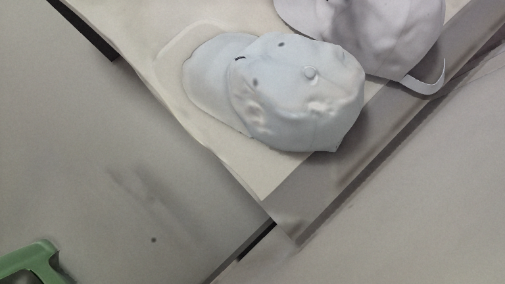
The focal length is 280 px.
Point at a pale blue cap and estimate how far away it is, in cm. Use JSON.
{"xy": [221, 78], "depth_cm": 42.4}
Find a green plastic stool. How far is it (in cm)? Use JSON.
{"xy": [10, 261], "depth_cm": 73.8}
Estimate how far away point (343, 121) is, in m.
0.368
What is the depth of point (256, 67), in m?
0.349
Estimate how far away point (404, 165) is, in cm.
39.3
